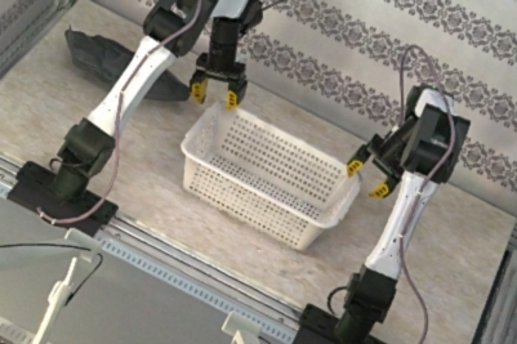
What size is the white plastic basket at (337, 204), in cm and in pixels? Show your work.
Physical span ≈ 35.5 cm
Opposite edges: (185, 134), (342, 218)
Span in the image = √((342 − 185)² + (218 − 134)²) = 178 px
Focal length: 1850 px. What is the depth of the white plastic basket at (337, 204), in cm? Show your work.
Depth = focal length × physical span ÷ span in the image = 1850 × 35.5 ÷ 178 = 369.0 cm
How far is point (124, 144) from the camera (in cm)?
378.8
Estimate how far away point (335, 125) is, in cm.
418.6
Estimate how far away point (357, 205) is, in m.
3.93
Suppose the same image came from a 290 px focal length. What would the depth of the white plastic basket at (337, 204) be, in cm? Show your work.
Depth = focal length × physical span ÷ span in the image = 290 × 35.5 ÷ 178 = 57.8 cm
